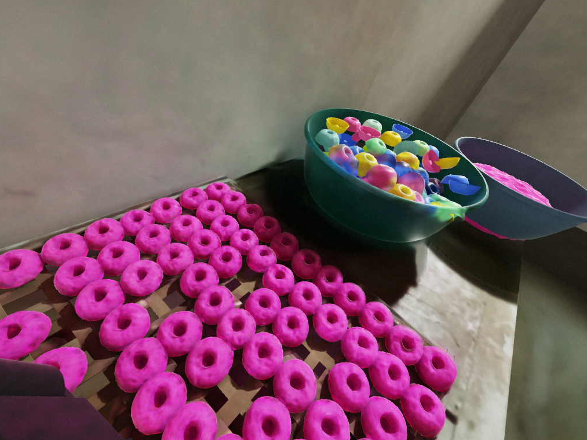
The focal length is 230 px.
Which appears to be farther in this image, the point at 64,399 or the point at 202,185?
the point at 202,185

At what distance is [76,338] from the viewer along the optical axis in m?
0.30

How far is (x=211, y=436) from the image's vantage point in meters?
0.25

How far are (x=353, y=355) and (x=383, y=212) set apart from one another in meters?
0.27

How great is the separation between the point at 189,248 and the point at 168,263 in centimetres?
4.5

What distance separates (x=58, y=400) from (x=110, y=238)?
1.075 feet

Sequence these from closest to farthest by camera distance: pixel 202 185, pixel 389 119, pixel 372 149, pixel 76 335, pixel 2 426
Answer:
pixel 2 426, pixel 76 335, pixel 202 185, pixel 372 149, pixel 389 119

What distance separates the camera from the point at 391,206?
0.46 metres

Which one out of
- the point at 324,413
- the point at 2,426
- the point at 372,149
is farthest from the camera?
the point at 372,149

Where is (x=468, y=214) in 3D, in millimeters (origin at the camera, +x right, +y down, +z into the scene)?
(539, -18, 703)

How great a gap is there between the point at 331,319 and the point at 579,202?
34.88 inches

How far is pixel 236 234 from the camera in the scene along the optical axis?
17.55 inches

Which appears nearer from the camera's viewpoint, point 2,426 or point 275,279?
point 2,426

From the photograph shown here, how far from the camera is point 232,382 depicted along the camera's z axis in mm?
307

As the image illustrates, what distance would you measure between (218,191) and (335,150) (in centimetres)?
28.1

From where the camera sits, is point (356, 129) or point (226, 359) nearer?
point (226, 359)

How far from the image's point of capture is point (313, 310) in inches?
14.95

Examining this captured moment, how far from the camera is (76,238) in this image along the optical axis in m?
0.37

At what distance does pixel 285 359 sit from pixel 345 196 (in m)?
0.33

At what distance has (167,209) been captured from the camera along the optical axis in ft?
1.54

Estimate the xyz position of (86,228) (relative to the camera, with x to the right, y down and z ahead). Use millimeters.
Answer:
(-364, 14, 404)

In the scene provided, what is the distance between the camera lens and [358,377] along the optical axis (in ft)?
1.04

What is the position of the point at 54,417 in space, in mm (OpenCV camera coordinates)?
(-114, 94, 110)
